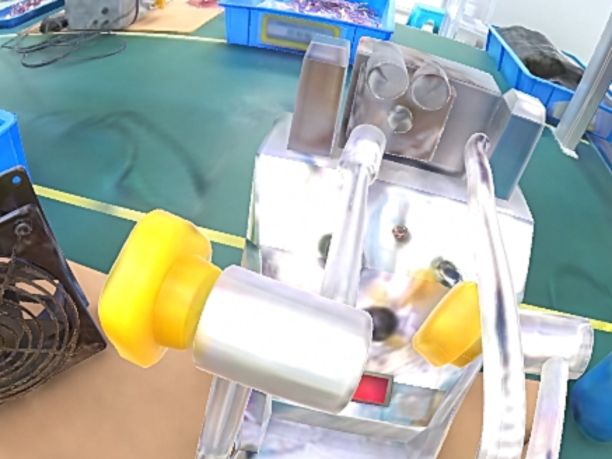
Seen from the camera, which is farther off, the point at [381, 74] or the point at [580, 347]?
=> the point at [381, 74]
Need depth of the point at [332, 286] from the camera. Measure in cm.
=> about 9.0 cm
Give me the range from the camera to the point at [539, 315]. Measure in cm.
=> about 10.9 cm
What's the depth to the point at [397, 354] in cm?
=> about 16.7 cm
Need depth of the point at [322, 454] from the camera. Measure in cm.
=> about 17.5 cm
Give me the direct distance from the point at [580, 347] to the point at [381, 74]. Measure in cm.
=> about 13.0 cm
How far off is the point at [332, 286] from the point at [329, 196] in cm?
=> about 9.4 cm
